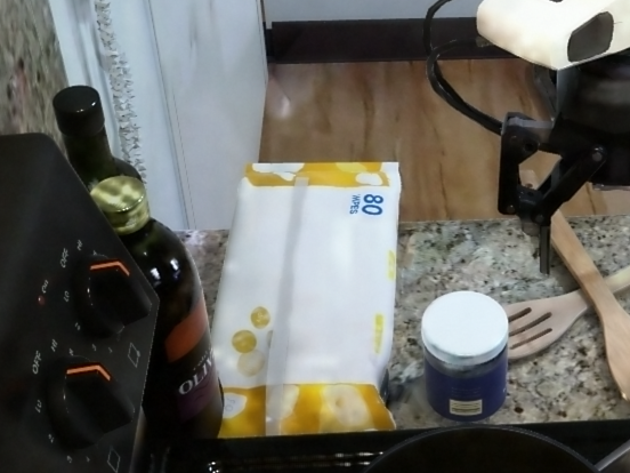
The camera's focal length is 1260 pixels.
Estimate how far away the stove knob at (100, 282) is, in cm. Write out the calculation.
Actual size ~ 4.5 cm
Edges: (85, 256), (124, 325)
Apparent size = sqrt((124 - 85)**2 + (325 - 256)**2) = 79 px
Depth = focal length * actual size / apparent size = 1260 * 4.5 / 79 = 71.8 cm
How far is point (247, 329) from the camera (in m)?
0.98
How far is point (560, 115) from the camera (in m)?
0.75
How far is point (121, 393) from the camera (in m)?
0.64
